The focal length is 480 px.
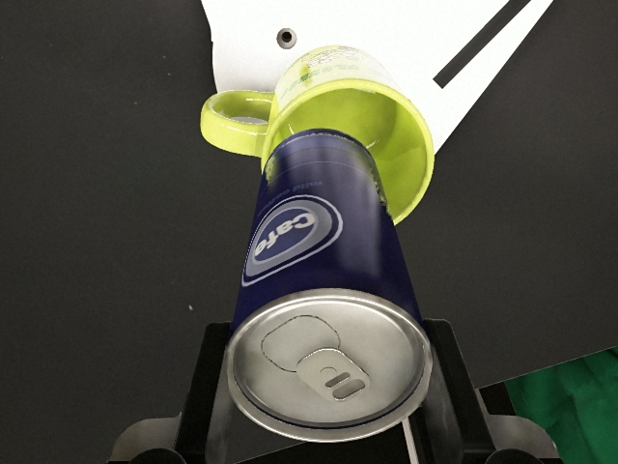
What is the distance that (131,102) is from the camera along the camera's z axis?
335mm

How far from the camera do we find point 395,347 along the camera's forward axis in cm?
11.5

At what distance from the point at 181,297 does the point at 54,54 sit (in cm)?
21.2

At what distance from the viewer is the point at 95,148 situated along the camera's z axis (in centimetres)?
35.2

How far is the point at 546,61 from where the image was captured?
0.33 meters

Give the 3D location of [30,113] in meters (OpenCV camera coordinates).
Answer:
(-0.196, -0.083, 0.338)

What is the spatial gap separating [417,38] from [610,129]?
0.17 m

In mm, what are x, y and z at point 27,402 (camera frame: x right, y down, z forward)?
(-287, 174, 491)

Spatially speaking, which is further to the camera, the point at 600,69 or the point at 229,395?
the point at 600,69

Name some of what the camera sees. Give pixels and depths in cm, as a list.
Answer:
- dark blue can (308, 287): 10.8 cm

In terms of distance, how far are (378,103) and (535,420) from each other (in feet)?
1.77

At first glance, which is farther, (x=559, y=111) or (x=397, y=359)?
(x=559, y=111)

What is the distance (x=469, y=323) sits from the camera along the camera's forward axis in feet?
1.46

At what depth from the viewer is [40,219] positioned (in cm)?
38.2

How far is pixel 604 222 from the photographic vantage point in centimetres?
39.2

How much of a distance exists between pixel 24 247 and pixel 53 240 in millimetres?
27

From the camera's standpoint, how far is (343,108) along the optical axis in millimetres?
311

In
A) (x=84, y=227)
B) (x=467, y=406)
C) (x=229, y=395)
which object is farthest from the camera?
(x=84, y=227)
